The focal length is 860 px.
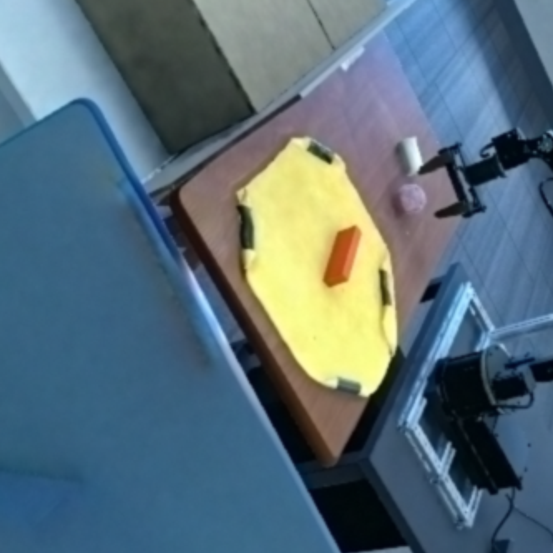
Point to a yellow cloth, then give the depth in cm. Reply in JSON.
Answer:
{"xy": [298, 236], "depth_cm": 97.1}

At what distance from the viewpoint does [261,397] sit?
157.3 cm

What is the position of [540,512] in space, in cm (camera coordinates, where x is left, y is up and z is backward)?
(-45.4, -40.5, -145.8)

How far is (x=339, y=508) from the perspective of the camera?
1.588m

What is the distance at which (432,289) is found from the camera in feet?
4.927

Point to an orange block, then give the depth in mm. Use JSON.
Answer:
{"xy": [341, 246], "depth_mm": 1013}

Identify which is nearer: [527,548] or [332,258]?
[332,258]

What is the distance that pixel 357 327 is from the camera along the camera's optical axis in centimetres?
101.9

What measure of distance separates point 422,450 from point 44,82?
0.672 metres

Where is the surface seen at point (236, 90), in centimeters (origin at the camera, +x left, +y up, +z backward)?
(4.3, 20.2, -93.2)

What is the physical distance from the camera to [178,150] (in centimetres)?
100.1

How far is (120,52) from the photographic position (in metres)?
0.967

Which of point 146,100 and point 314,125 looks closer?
point 146,100

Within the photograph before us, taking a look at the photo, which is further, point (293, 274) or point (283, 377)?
point (293, 274)

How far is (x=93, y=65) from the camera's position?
0.954m

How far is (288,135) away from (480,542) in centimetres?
66.9

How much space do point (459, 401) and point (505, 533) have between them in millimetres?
292

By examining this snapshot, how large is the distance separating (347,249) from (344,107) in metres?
0.258

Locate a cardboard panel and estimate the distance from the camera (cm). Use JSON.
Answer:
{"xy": [196, 158], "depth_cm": 90.1}

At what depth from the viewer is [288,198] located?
97.8 centimetres
